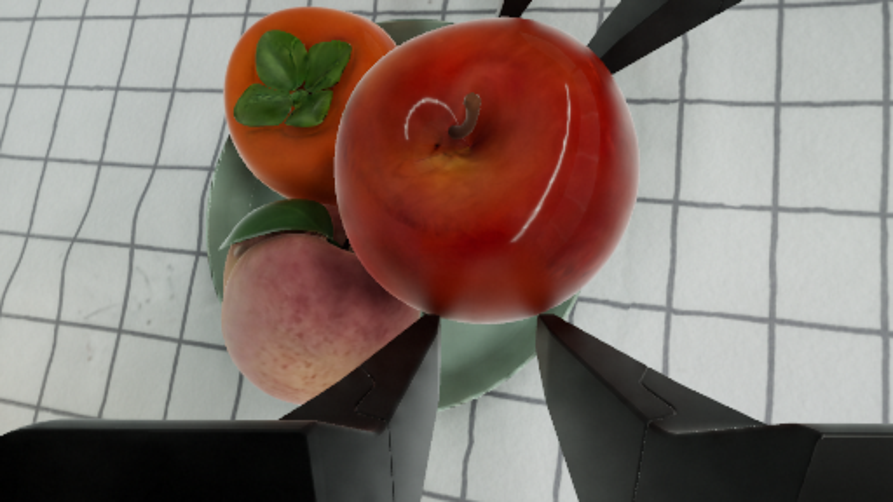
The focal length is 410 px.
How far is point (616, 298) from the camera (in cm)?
18.2
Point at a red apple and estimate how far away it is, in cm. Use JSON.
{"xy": [435, 182], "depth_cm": 8.4}
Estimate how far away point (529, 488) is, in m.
0.178
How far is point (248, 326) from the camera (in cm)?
12.9
